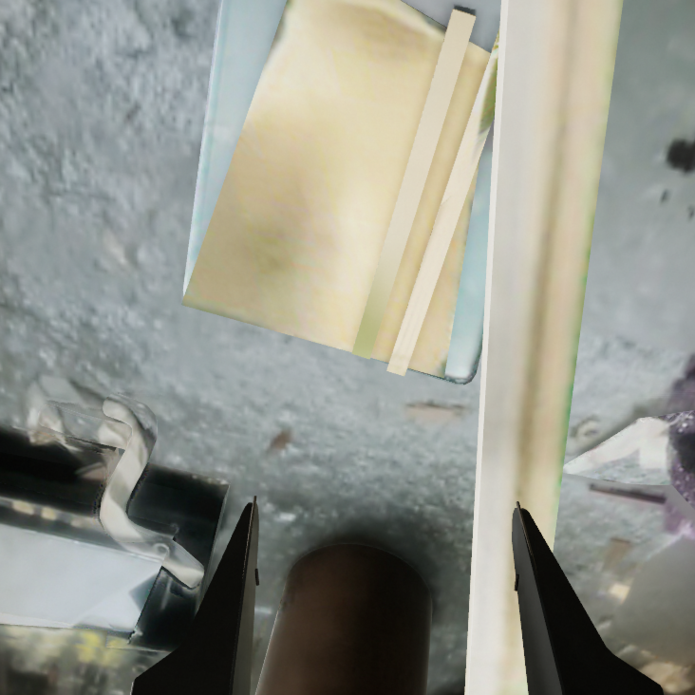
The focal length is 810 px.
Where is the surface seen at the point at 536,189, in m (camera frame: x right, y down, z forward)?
(0.027, -0.022, 0.116)

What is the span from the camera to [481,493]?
5.70 inches

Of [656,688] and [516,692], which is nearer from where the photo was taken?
[656,688]

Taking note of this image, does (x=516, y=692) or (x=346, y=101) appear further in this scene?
(x=346, y=101)

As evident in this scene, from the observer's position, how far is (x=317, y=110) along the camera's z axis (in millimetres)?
541

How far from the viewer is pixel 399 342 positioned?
0.612 m

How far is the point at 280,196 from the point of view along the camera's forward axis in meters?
0.574

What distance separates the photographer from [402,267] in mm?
589

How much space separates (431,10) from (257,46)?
0.112 m

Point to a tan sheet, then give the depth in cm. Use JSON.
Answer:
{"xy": [347, 142], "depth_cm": 55.0}

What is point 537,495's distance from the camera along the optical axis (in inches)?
5.72

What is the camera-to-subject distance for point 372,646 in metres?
0.821

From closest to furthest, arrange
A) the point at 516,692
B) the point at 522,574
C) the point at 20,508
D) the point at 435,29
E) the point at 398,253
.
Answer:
1. the point at 522,574
2. the point at 516,692
3. the point at 435,29
4. the point at 398,253
5. the point at 20,508

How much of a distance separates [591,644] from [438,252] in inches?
18.91

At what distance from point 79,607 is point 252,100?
61.2 centimetres

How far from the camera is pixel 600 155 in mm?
114

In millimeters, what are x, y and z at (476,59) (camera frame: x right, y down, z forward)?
(80, -180, 514)

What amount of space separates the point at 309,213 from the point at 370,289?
7.1cm
